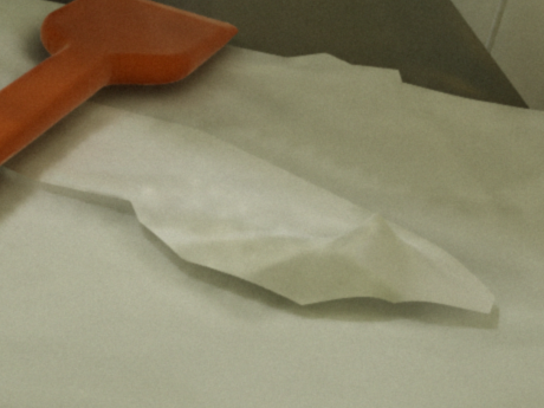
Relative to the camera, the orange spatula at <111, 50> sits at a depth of 69 centimetres.
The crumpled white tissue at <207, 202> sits 62 centimetres from the camera.
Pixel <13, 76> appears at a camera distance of 69 centimetres.
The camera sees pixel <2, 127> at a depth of 61 centimetres.
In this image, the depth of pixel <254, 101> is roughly 72 centimetres.
